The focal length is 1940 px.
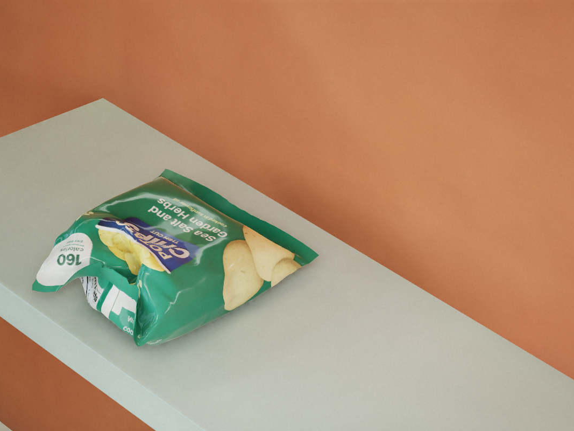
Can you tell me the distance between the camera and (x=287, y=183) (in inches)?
50.17

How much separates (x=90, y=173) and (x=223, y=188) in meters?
0.090

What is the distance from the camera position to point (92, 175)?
4.270ft

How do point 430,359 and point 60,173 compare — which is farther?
point 60,173

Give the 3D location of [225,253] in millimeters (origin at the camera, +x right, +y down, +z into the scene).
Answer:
(-37, 23, 1160)

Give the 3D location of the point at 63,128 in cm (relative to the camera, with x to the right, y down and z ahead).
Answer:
(-15.6, -6.1, 135.1)

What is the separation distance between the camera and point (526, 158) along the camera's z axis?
1.104 meters

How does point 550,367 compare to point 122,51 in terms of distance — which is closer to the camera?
point 550,367

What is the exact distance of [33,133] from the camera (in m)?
1.342

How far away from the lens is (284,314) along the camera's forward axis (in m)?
1.181

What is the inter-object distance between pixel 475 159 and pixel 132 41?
1.019 ft

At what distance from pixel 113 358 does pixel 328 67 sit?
0.743 feet

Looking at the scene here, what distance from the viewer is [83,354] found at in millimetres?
1146

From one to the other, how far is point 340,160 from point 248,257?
0.101 metres

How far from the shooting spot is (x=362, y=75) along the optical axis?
3.867ft

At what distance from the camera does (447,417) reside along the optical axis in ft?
3.634

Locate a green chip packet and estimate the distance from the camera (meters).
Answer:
[163, 238], 1.168 meters
